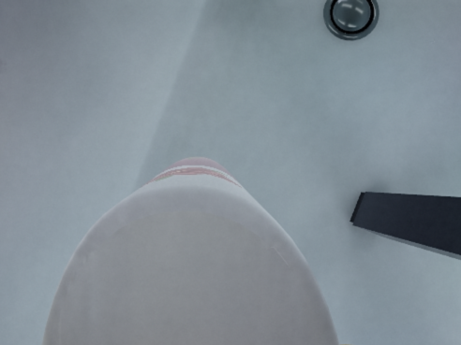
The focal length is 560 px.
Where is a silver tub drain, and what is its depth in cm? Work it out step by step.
Position in the image: (351, 11)
Edges: (332, 15), (370, 15)
Span in pixels = 370 - 332 = 38 px
Real span ≈ 4.3 cm
Distance = focal length · real span / span in pixels = 560 · 4.3 / 38 = 63.4 cm
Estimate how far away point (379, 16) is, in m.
0.664
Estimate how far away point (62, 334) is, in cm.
6.3
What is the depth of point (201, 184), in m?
0.071
